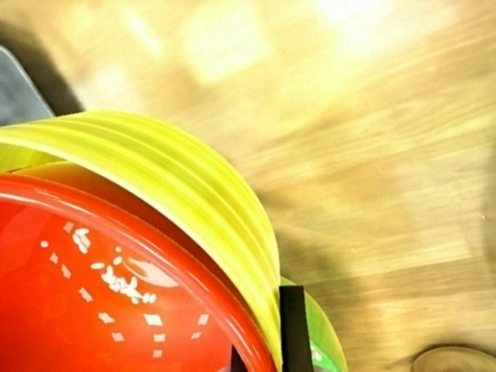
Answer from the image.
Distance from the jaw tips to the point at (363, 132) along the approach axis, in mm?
roughly 145 mm
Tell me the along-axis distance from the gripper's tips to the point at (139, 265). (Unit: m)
roughly 0.033 m
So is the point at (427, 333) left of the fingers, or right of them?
right
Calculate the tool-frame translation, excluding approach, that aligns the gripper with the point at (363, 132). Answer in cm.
right by 6.2 cm / down by 1.0 cm
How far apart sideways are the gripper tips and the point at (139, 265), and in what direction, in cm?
left by 4.4 cm
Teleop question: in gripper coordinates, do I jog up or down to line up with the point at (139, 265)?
down
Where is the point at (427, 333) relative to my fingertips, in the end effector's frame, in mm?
right by 122 mm / down by 157 mm / forward by 125 mm
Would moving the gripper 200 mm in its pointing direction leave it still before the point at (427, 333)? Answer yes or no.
no
